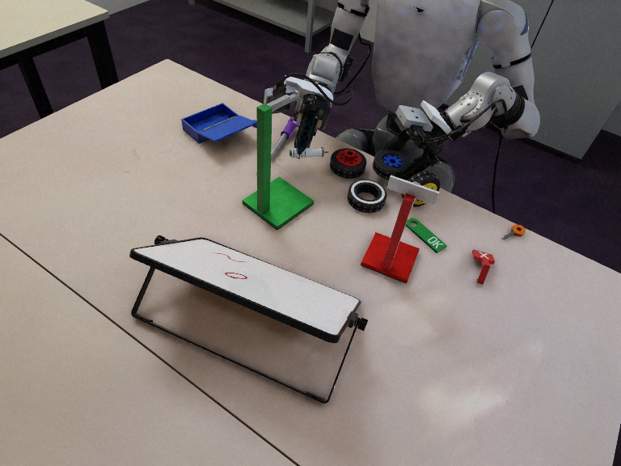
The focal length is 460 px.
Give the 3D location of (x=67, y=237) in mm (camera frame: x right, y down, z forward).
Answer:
(-397, 7, 745)

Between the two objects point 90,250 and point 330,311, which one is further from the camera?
point 90,250

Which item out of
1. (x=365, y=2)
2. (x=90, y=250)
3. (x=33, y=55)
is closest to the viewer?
(x=90, y=250)

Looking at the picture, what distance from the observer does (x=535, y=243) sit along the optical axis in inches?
32.46

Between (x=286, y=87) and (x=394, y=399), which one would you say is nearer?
(x=394, y=399)

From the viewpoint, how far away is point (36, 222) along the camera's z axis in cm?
76.1

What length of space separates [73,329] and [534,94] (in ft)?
7.514

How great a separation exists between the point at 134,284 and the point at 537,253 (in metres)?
0.682

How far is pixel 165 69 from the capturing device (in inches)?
43.98

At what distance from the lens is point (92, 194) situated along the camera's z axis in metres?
0.814

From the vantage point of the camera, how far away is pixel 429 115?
2.600 ft

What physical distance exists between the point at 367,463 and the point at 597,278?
0.520m

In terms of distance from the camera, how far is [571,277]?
0.779 metres

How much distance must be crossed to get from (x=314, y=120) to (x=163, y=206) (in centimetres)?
31.1

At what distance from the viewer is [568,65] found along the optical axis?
207.6 centimetres

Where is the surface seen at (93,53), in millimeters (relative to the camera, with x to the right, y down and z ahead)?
(-660, -544, 1385)

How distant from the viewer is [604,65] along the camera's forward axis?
1996 mm
